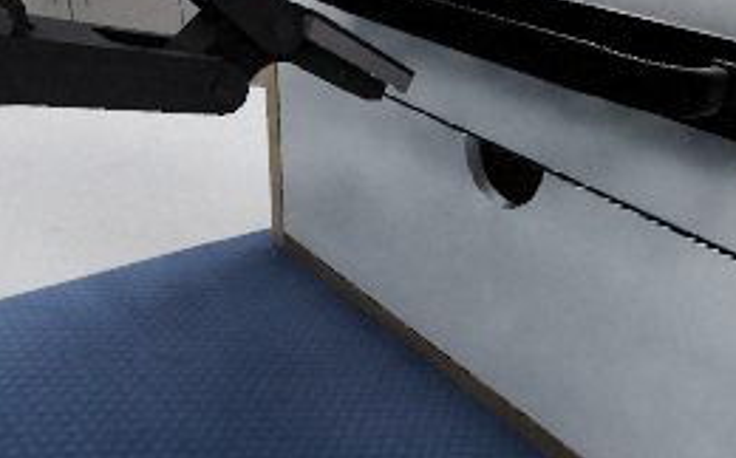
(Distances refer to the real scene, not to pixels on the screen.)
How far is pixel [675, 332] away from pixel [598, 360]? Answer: 0.036 metres
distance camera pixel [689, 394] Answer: 0.173 metres
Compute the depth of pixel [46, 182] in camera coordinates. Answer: 0.555 metres
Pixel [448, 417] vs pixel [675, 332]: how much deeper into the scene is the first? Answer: 0.086 metres
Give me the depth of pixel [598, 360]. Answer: 0.202 metres
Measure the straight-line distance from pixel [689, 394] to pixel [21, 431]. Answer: 0.239 metres
